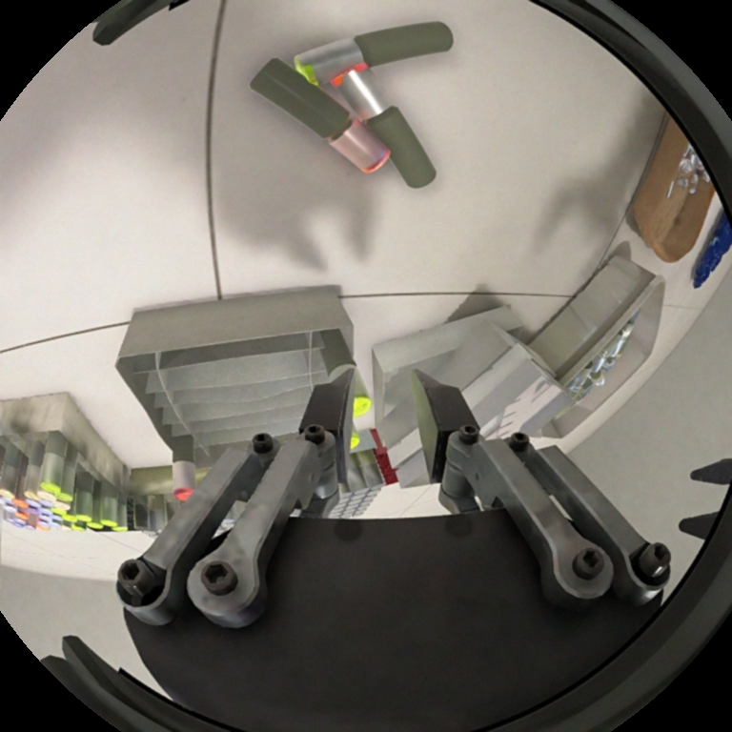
**Question:** Of the vial at <389, 132> and pixel <461, 352>, which is a longer way from the camera?
A. the vial at <389, 132>
B. pixel <461, 352>
**Answer:** B

**Question:** Could you figure out which of pixel <50, 418> and pixel <91, 503> is farther away?
A. pixel <50, 418>
B. pixel <91, 503>
**Answer:** B

**Question:** Say the depth of pixel <337, 343>.
A. 29.0 cm
B. 19.7 cm
C. 13.4 cm
**Answer:** B

